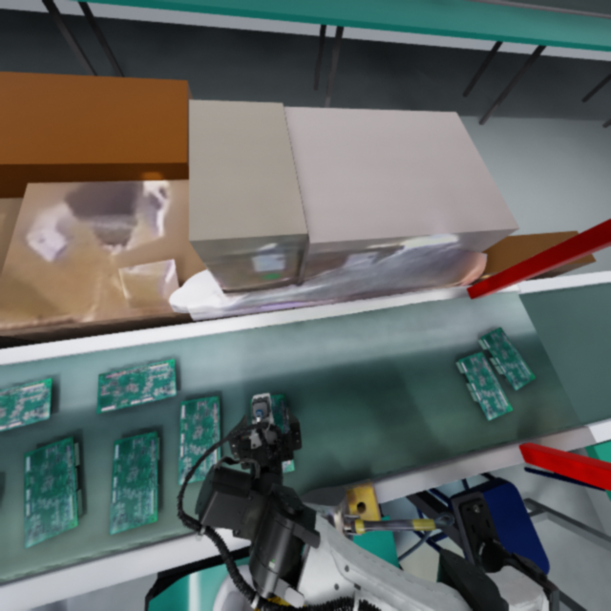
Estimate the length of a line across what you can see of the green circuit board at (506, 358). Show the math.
Real size: about 8.8 cm
Edge pixels: (494, 367), (517, 351)
Size in the image = sqrt((517 - 494)^2 + (367 - 351)^2) = 28 px
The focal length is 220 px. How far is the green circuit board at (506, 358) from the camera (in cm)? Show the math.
Distance from the camera = focal length * real size / size in the image = 220 * 8.8 / 28 = 69.1 cm
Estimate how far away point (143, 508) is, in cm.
44.1
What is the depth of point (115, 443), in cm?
46.9
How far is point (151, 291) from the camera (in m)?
0.611
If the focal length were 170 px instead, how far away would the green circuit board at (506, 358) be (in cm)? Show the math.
Distance from the camera = focal length * real size / size in the image = 170 * 8.8 / 28 = 53.4 cm
